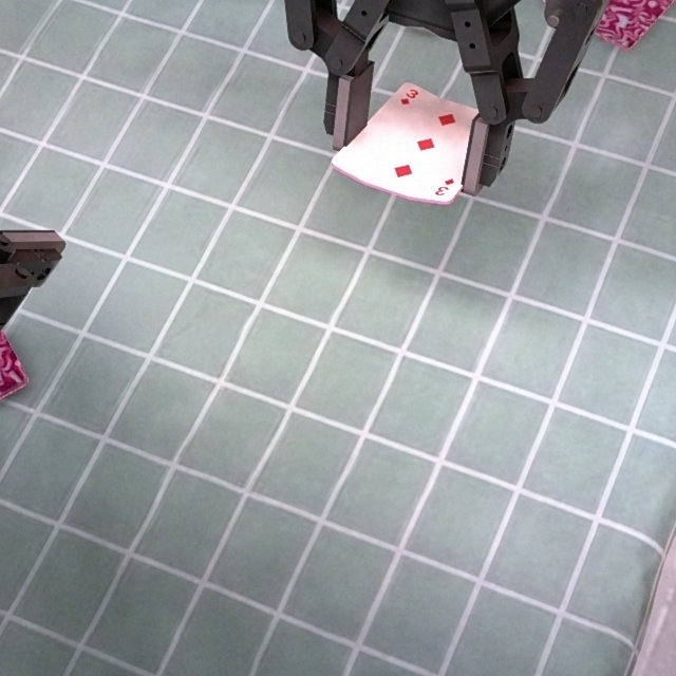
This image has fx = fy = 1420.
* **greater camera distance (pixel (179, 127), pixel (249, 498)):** pixel (179, 127)
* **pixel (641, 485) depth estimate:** 64.4cm
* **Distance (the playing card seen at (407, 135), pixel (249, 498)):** 18.1cm
